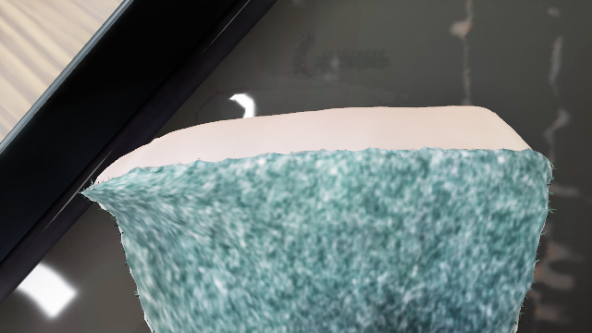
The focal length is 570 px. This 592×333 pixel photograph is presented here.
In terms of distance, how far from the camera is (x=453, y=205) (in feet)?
0.203

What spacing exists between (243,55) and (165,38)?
2.3 cm

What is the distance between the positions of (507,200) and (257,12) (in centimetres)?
9.4

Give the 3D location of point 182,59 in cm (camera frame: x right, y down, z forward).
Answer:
(-2.8, -2.6, 14.0)

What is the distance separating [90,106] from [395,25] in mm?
74

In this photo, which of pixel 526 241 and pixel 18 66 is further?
pixel 18 66

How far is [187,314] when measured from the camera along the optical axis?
7.0 centimetres

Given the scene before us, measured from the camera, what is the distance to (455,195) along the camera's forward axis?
0.062m

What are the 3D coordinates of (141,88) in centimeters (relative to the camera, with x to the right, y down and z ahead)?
(-3.6, -1.8, 13.5)

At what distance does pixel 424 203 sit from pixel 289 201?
1.4 cm

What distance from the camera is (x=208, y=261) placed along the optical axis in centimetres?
6.6

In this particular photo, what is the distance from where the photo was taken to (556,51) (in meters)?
0.137

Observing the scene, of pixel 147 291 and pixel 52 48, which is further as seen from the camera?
pixel 52 48

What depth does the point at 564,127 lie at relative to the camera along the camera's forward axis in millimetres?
139

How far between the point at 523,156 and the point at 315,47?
0.284ft

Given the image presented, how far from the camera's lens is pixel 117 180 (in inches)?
2.43

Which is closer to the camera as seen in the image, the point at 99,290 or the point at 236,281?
the point at 236,281

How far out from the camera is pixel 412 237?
6.2 centimetres

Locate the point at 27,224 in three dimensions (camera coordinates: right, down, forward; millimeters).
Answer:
(-67, 15, 144)

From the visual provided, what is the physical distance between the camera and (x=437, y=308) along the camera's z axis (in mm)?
66
